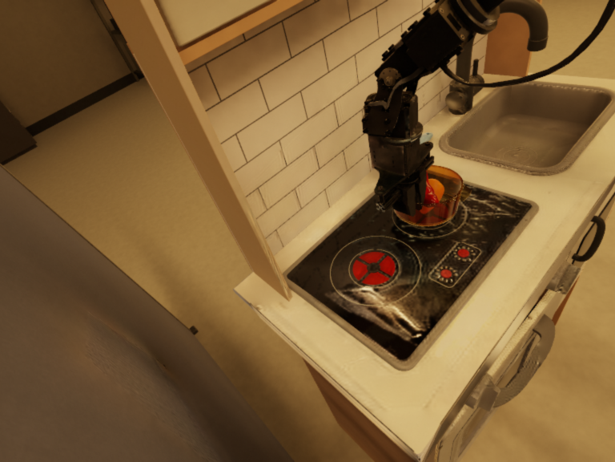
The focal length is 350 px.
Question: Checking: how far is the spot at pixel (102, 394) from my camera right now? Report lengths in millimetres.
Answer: about 294 millimeters

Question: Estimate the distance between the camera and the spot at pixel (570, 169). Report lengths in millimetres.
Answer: about 475 millimeters

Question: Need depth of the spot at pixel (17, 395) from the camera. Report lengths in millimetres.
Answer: about 200 millimeters

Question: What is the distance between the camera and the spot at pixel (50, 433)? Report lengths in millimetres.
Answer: about 199 millimeters

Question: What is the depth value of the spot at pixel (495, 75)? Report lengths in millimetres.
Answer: about 690 millimeters

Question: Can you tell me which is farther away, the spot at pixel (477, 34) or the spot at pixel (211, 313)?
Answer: the spot at pixel (211, 313)

